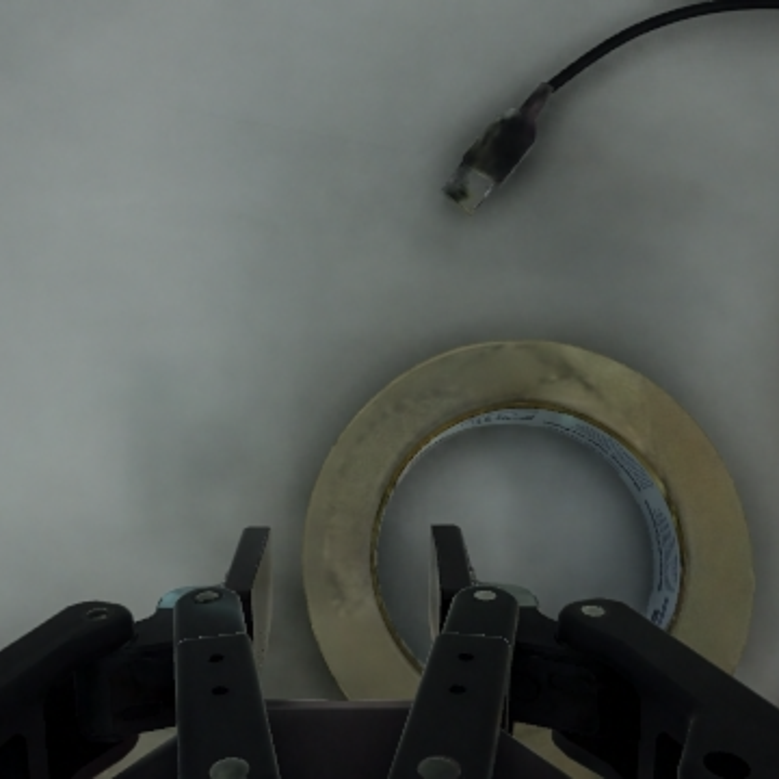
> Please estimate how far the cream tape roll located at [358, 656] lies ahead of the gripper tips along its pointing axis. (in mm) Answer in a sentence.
Along where the gripper points, the separation between its tips and the cream tape roll located at [358, 656] is 9 mm.
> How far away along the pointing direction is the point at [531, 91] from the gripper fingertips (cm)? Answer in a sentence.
Moving straight along its axis, the tool tip reaches the level of the point at [531, 91] after 10 cm.
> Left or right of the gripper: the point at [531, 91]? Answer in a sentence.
To grasp the point at [531, 91], the jaws have to slide right.
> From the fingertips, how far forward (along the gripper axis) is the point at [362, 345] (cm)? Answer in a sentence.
The approach-axis offset between the TCP and the point at [362, 345] is 7 cm.
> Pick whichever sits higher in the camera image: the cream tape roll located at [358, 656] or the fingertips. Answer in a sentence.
In the camera image, the fingertips appear higher than the cream tape roll located at [358, 656].
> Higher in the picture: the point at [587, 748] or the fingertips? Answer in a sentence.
In the picture, the fingertips appear higher than the point at [587, 748].
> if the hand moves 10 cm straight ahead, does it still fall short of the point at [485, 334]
No.
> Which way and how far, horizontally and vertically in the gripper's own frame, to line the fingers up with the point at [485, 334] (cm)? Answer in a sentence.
To line the gripper up with the point at [485, 334] in its own frame, it should move 4 cm right and 4 cm up.
